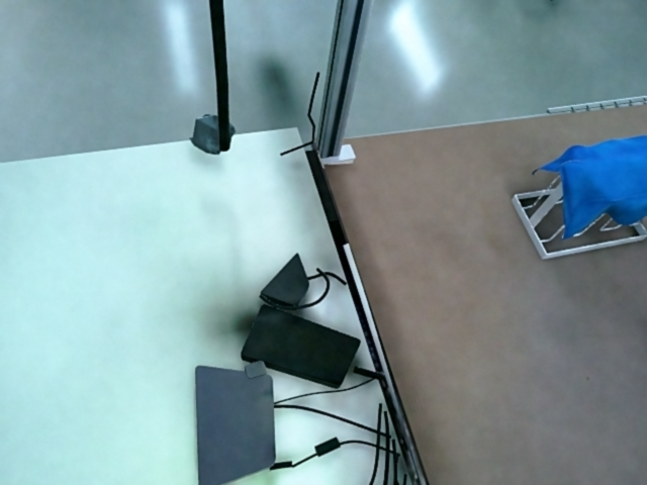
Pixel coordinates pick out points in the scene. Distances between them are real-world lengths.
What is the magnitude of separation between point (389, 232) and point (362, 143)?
0.210 meters

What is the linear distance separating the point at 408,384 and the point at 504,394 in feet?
0.504

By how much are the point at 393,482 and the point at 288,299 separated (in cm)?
29.9

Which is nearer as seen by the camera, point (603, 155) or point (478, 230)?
point (603, 155)

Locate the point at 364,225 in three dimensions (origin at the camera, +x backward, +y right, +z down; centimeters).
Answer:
(-89.8, 7.3, -3.0)

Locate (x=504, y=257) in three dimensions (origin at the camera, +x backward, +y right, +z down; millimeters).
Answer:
(-904, 327, 26)

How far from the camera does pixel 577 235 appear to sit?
0.949m

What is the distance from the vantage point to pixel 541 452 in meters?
0.737

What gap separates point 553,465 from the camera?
73.0 centimetres

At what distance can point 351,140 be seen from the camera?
1002 mm

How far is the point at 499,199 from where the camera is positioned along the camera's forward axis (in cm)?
97.1

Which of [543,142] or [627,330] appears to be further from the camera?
[543,142]

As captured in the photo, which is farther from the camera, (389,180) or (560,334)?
(389,180)

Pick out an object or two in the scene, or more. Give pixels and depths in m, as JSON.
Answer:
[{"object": "big adapter", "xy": [320, 353], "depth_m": 0.744}, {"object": "small computer", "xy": [223, 416], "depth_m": 0.682}, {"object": "white wire rack", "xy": [543, 211], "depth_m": 0.890}, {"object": "blue cloth", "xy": [615, 170], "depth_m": 0.803}]

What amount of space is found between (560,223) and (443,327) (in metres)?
0.341

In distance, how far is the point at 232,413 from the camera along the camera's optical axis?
0.686 meters

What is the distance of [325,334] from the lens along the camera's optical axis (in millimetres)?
759

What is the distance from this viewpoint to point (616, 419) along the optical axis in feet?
2.544
